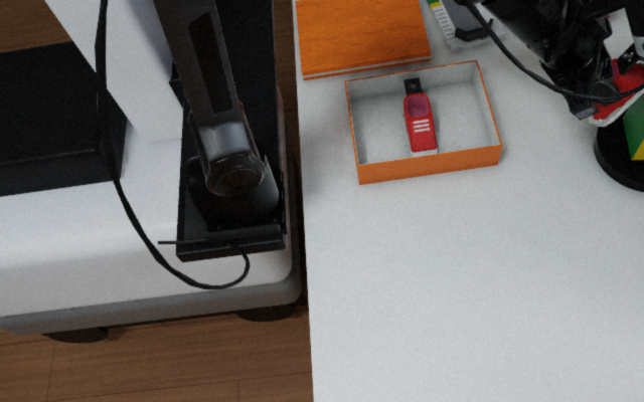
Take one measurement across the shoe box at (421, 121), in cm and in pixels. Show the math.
Real span ≈ 19.4 cm
Opposite edges: (351, 132), (492, 111)
Apparent span = √((492 - 351)² + (132 - 111)²) = 143 px
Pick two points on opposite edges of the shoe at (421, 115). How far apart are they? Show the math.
Real span ≈ 3.9 cm
Opposite edges: (403, 119), (432, 114)
Apparent span = √((432 - 403)² + (119 - 114)²) = 29 px
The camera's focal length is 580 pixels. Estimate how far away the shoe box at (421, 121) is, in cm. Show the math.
Distance = focal length × real span / apparent span = 580 × 19.4 / 143 = 78.7 cm
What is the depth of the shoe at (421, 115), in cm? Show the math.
Distance = focal length × real span / apparent span = 580 × 3.9 / 29 = 78.0 cm
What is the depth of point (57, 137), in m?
0.937
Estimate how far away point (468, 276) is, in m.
0.699
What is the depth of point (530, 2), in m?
0.523
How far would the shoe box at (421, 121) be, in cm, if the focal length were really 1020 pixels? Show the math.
Distance = focal length × real span / apparent span = 1020 × 19.4 / 143 = 138.4 cm
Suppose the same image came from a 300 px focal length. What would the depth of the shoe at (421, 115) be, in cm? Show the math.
Distance = focal length × real span / apparent span = 300 × 3.9 / 29 = 40.3 cm
